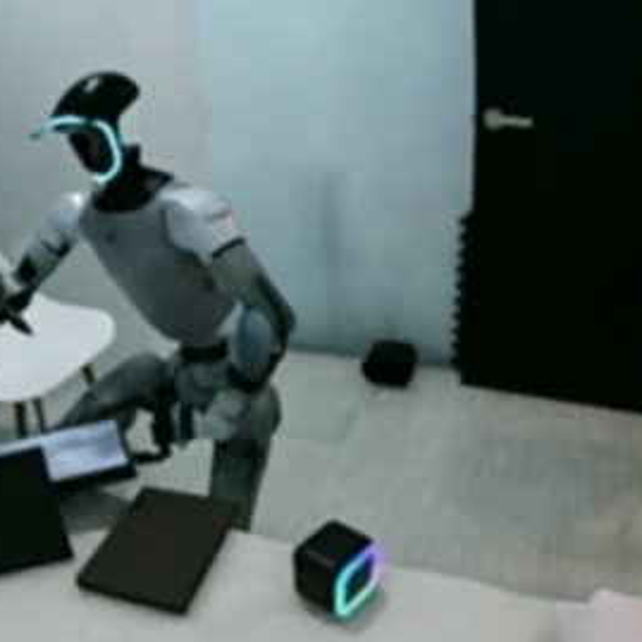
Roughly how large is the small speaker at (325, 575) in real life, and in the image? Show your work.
Actual size ≈ 10.2 cm
Endpoints: (303, 598), (367, 534)
Size in the image = √((367 - 303)² + (598 - 534)²) = 91 px
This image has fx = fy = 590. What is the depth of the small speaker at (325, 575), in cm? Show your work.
Distance from the camera = focal length × actual size / size in the image = 590 × 10.2 / 91 = 66.1 cm
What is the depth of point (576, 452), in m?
1.611
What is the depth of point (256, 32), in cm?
178.1
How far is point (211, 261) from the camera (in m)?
0.804
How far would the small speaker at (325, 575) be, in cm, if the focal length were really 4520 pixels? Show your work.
Distance from the camera = focal length × actual size / size in the image = 4520 × 10.2 / 91 = 506.6 cm
